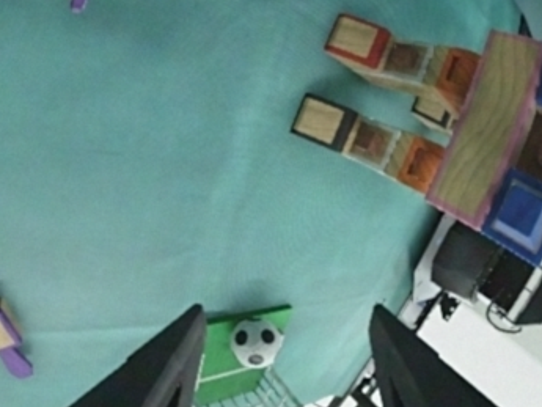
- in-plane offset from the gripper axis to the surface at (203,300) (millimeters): left by 67 and down by 83
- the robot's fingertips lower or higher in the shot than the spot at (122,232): lower
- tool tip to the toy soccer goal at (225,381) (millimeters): 253
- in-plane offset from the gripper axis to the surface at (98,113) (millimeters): left by 98 and up by 70
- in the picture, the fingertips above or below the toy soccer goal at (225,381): above
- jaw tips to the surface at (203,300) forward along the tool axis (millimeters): 119
